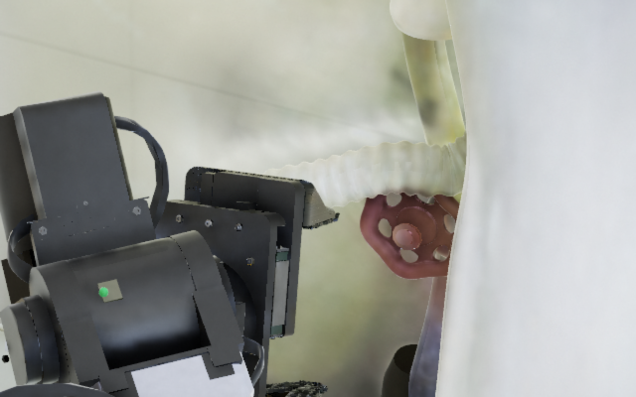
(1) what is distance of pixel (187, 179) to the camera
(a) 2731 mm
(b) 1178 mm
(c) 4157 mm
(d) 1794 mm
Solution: b
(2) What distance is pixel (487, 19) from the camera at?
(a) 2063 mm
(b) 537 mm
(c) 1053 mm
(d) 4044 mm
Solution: c
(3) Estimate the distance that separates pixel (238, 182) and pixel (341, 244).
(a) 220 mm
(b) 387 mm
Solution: b
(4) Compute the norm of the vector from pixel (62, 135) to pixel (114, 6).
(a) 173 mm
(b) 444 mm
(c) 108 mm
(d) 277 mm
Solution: b
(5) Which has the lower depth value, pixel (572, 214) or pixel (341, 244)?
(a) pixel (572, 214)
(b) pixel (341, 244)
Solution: a
